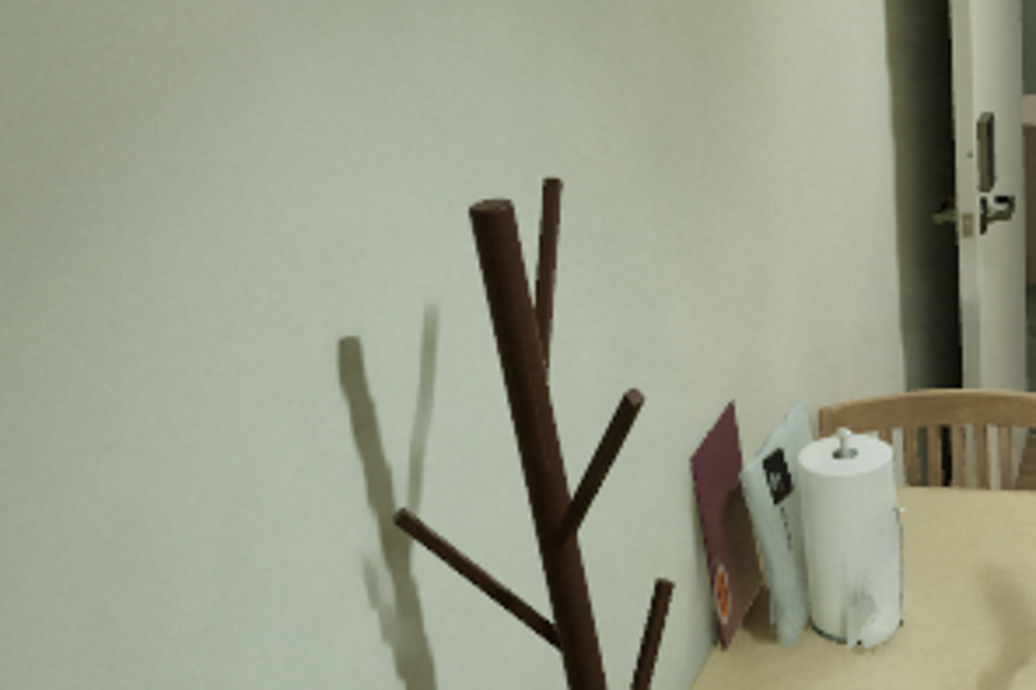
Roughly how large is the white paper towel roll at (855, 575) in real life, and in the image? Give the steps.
Real span ~ 28.8 cm
Edge pixels: (845, 459), (861, 643)
Span in the image = sqrt((861 - 845)**2 + (643 - 459)**2) = 185 px
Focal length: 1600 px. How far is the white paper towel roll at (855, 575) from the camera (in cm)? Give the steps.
Depth = focal length * real span / span in the image = 1600 * 28.8 / 185 = 249.1 cm
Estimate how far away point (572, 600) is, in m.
1.466
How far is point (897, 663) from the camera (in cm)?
237.9
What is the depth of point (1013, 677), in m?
2.311
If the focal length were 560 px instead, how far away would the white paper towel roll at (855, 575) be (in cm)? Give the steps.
Depth = focal length * real span / span in the image = 560 * 28.8 / 185 = 87.2 cm
